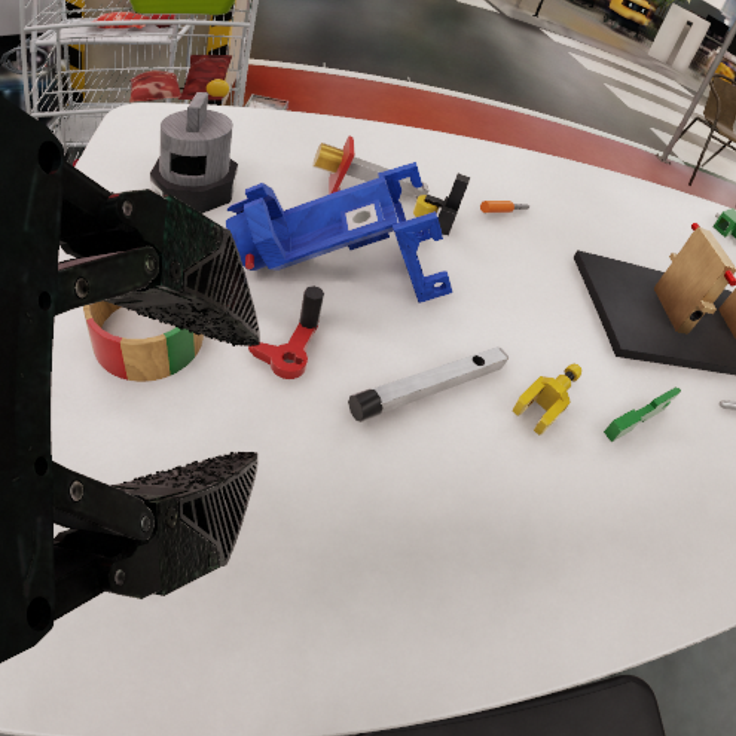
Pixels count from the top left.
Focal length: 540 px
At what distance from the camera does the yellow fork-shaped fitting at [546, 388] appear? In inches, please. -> 13.7 inches.
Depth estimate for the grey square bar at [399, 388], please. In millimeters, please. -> 331 millimeters.
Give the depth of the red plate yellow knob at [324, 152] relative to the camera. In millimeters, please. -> 456 millimeters.
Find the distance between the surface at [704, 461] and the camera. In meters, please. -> 0.363 meters.
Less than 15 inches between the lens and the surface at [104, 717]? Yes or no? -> Yes.
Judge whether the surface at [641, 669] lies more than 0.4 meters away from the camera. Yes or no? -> Yes.
